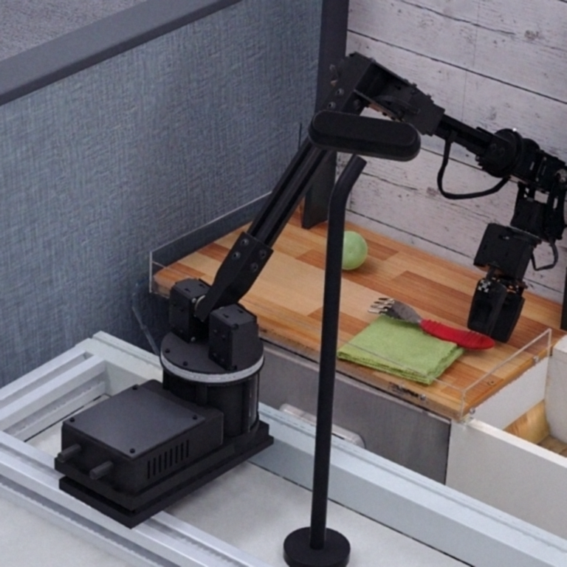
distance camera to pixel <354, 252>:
7.6 ft
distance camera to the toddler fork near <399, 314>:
7.3 ft
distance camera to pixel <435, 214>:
7.7 ft
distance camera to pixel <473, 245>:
7.7 ft
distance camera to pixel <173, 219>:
7.8 ft
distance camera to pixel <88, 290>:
7.5 ft
